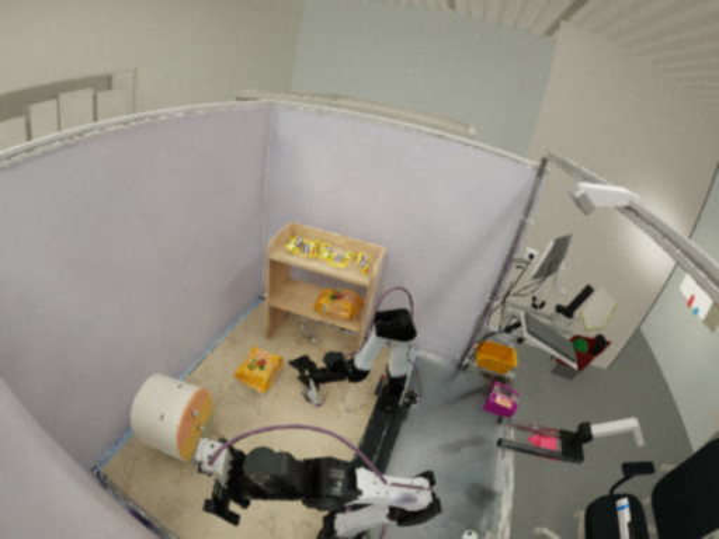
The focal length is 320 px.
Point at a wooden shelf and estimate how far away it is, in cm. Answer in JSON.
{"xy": [280, 295], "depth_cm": 128.3}
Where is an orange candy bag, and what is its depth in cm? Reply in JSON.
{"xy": [259, 375], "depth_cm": 109.6}
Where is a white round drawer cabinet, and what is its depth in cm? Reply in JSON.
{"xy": [181, 417], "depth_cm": 69.9}
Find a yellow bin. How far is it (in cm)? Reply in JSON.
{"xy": [499, 355], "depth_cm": 146.3}
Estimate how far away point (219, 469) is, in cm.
38.0
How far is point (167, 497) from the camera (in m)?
0.670
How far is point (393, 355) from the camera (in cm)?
105.0
